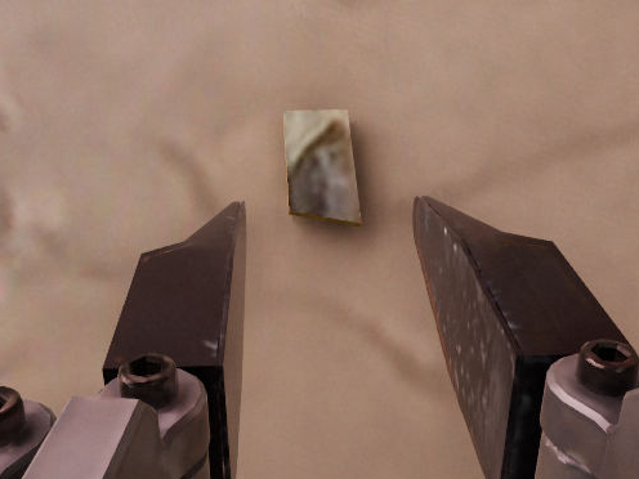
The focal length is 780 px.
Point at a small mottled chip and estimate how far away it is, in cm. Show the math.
Position in the image: (329, 153)
Opposite edges: (319, 109), (325, 221)
Span in the image = sqrt((325 - 319)**2 + (221 - 109)**2) = 112 px
Real span ~ 2.3 cm
Distance from the camera = focal length * real span / span in the image = 780 * 2.3 / 112 = 16.0 cm
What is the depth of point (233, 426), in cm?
9.0
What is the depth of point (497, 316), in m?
0.08
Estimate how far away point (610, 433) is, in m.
0.07
